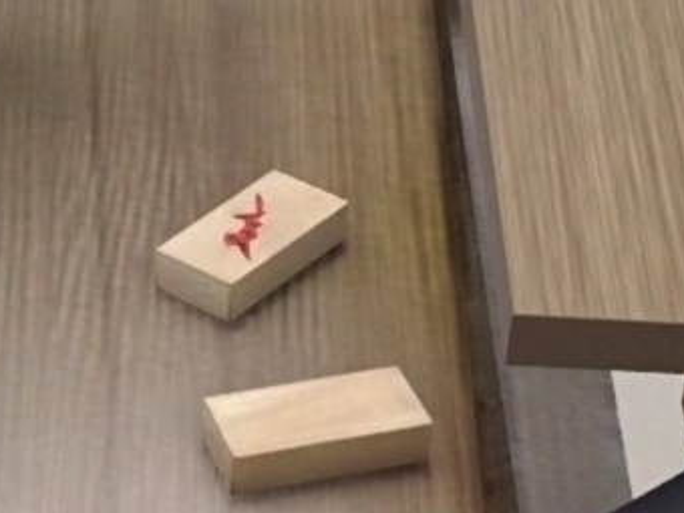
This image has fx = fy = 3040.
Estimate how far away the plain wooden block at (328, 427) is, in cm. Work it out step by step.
Actual size ≈ 6.4 cm
Endpoints: (209, 448), (426, 411)
Apparent size = √((426 - 209)² + (448 - 411)²) = 220 px
Distance from the camera = focal length × actual size / apparent size = 3040 × 6.4 / 220 = 88.4 cm
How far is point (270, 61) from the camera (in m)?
1.065
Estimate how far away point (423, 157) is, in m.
1.022
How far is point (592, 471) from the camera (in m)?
0.889
